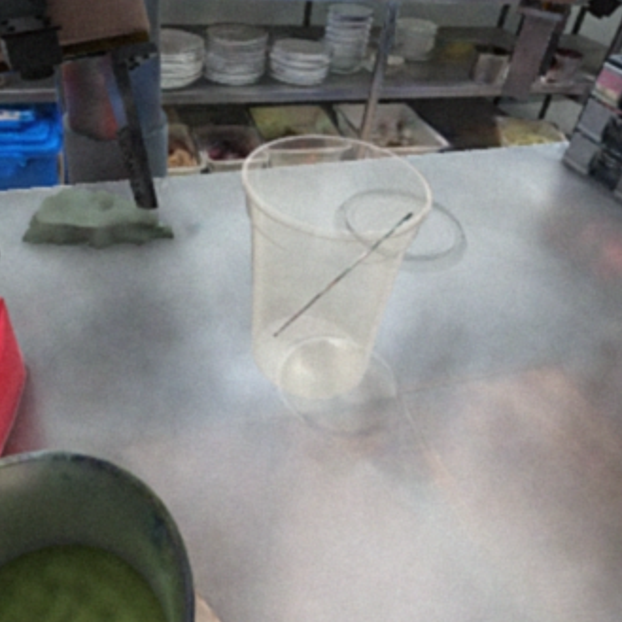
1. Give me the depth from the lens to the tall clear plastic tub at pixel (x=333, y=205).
It's roughly 491 mm from the lens.
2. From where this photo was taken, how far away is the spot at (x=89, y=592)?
Estimated at 343 mm.
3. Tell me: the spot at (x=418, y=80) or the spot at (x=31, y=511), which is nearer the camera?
The spot at (x=31, y=511) is closer to the camera.
